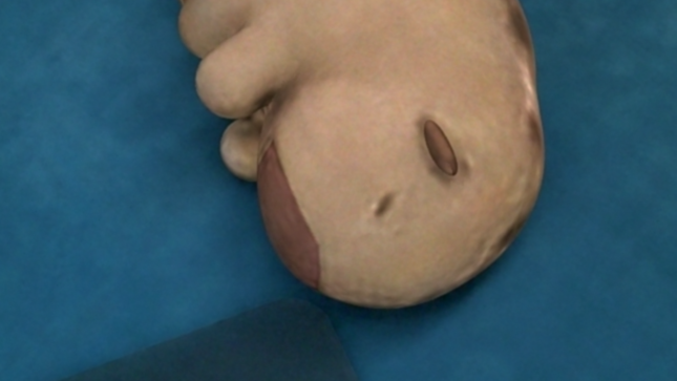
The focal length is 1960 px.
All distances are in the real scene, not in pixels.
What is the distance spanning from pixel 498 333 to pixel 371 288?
77 mm

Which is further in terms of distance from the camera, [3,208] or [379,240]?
[3,208]

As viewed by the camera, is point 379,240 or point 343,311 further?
point 343,311

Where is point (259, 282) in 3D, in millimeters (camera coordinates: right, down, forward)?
(-33, 39, 819)

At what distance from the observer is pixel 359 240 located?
744mm

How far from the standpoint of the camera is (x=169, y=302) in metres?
0.814

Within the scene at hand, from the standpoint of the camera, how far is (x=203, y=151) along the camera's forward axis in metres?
0.854

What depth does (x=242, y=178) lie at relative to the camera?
0.833 m

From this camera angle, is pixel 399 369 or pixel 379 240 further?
pixel 399 369

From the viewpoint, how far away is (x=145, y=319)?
31.89 inches

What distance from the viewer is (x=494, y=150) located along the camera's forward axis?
0.748m

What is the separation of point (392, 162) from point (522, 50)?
0.281ft

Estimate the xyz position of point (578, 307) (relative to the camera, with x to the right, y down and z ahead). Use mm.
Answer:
(100, 48, 812)

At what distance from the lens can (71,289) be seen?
0.818 m

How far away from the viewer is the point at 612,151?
85.2cm

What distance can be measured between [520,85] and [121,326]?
19.2 cm
